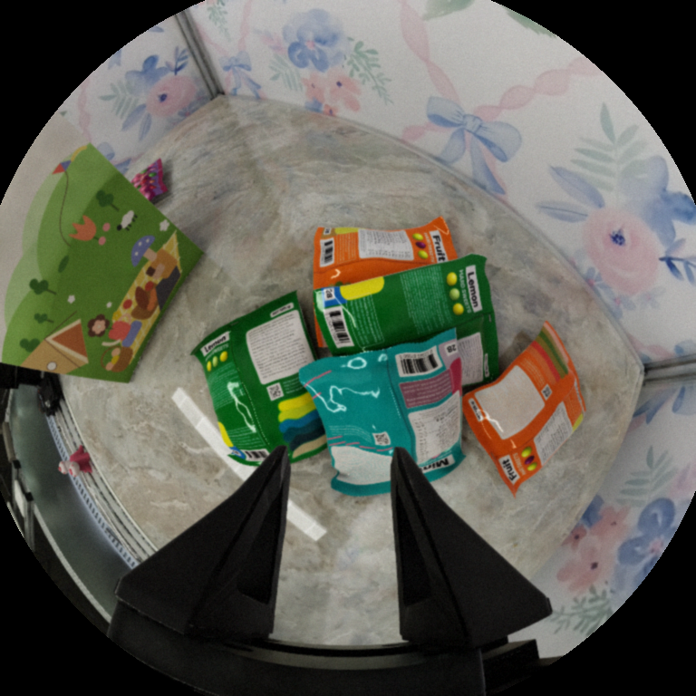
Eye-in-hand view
Q1. Looking at this photo, is the paper bag @ (103, 244) or the red toy @ (82, 465) farther from where the picture was taken?
A1. Farther: the red toy

Q2. What is the distance between the orange snack bag @ (529, 409) and the teal blue snack bag @ (395, 381), measured point to point?
A2. Straight line: 14.6 cm.

Q3. How long would a straight line from the surface at (470, 205) to the surface at (274, 214) be?
A3. Estimated: 26.2 cm.

Q4. I need the actual distance from the red toy @ (82, 465) to the paper bag @ (103, 244), not the on-screen one.
A4. I get 37.8 cm.

Q5. Say whether the orange snack bag @ (529, 409) is located less than 13 cm from the camera that shot this. (yes/no)
A5. No

Q6. Distance of the surface at (338, 394) from the lens?
A6. 20.1 cm.

Q7. The surface at (122, 477) is how far from the camera?
A7. The surface at (122, 477) sits about 24.7 cm away.

Q8. How much distance separates the camera from the teal blue snack bag @ (395, 381)?
A8. It's roughly 18.3 cm from the lens.

